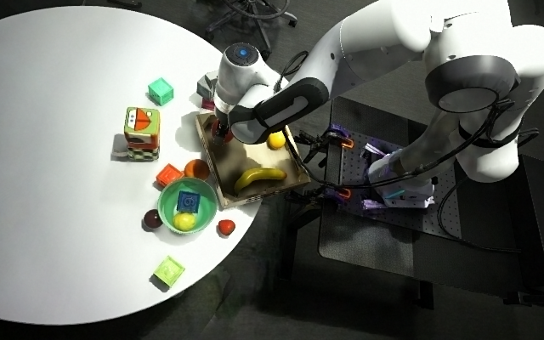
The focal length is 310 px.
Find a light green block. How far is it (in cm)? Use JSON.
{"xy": [165, 274], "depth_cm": 74.6}
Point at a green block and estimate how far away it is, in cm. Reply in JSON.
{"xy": [160, 96], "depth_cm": 92.8}
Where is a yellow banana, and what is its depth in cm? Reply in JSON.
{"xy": [272, 172], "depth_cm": 94.8}
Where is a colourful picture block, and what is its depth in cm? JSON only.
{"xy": [144, 125], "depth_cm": 76.7}
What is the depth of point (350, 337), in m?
1.577
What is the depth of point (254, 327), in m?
1.470
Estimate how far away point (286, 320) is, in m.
1.523
